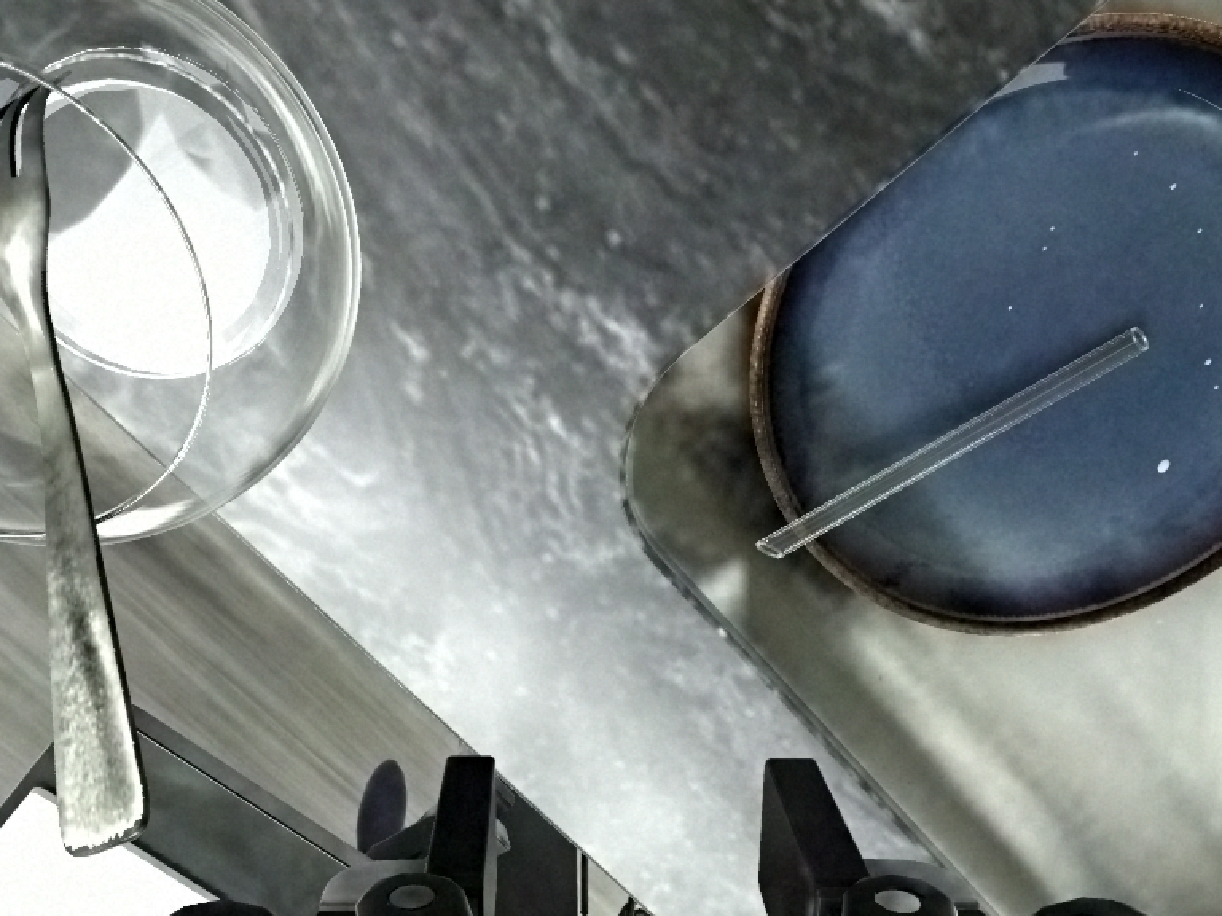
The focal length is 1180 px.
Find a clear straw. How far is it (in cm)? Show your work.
Pixel: (848, 508)
Edge pixels: (765, 552), (1145, 335)
Span in pixels = √((1145 - 765)² + (552 - 335)²) = 438 px
Physical span ≈ 15.5 cm
Distance = focal length × physical span / span in pixels = 1180 × 15.5 / 438 = 41.8 cm
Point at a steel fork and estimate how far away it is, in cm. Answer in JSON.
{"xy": [85, 746], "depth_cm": 20.9}
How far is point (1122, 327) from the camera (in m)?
0.433
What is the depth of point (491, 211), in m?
0.296
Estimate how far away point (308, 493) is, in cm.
33.2
